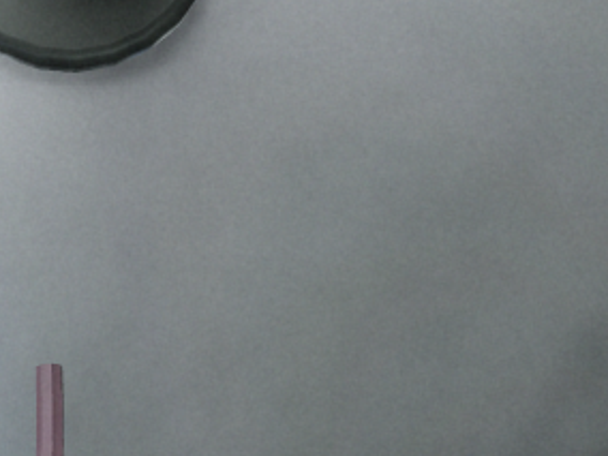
Query: Please report the distance between the lens and the point at [602, 281]. Give it in millimetres. Reply in plain English.
Result: From where the picture was taken, the point at [602, 281] is about 271 millimetres away.
Query: Estimate how far from the lens the point at [386, 392] is. Give it in millimetres. Reply in plain English.
Result: The point at [386, 392] appears at a camera distance of 265 millimetres.
Query: Please report the distance between the lens and the point at [478, 337]. Give it in millimetres. Reply in plain English.
Result: The z-distance from the camera to the point at [478, 337] is 268 millimetres.
Query: Distance of the point at [557, 270] from camera < 200 millimetres? Reply YES or NO.
Result: NO
